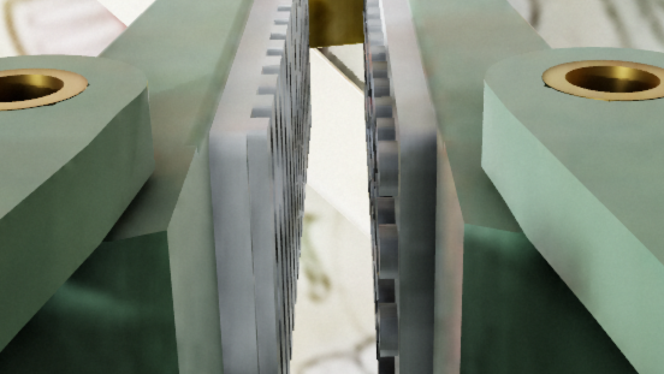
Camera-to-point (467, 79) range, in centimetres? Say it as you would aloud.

six centimetres

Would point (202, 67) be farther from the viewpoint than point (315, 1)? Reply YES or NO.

NO

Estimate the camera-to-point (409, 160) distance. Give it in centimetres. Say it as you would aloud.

six centimetres

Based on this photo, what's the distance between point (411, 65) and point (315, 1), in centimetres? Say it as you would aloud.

five centimetres

